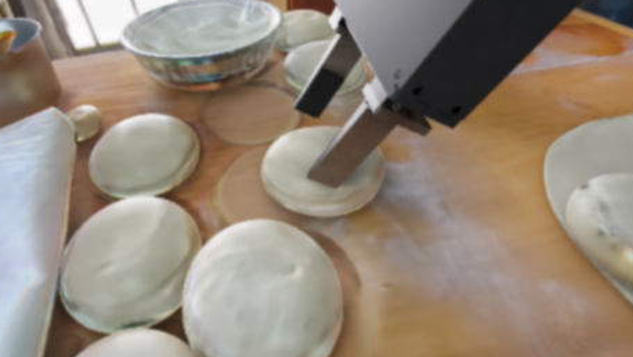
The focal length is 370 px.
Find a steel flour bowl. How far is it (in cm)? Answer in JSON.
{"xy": [212, 28], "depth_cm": 52.0}
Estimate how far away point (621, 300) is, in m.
0.233
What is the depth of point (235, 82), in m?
0.449
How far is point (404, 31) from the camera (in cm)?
19.4
